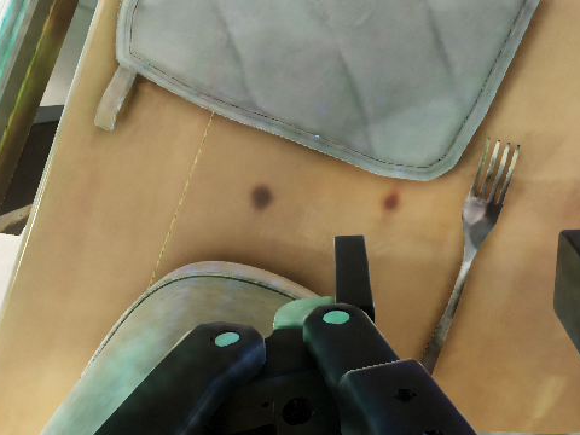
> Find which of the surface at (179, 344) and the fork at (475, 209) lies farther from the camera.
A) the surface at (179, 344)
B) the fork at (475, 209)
B
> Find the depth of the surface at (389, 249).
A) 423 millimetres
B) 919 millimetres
A
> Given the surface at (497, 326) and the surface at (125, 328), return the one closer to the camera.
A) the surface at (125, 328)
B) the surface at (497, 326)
A
